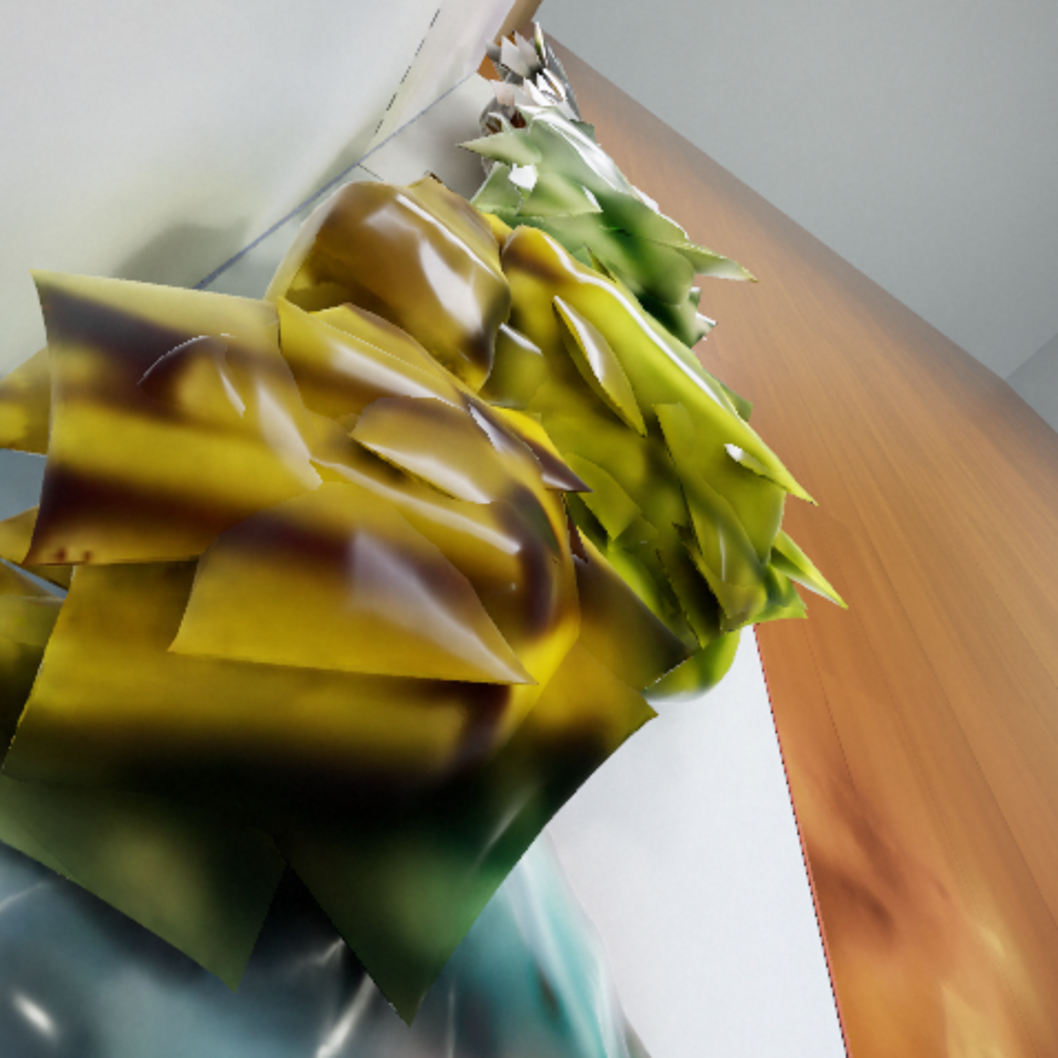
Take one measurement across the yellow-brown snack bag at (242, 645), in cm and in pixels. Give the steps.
True span ≈ 13.1 cm
Opposite edges: (97, 895), (420, 344)
Apparent span = √((420 − 97)² + (895 − 344)²) = 639 px
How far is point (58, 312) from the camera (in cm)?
14.8
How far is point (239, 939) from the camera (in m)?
0.117
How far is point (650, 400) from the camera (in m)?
0.311
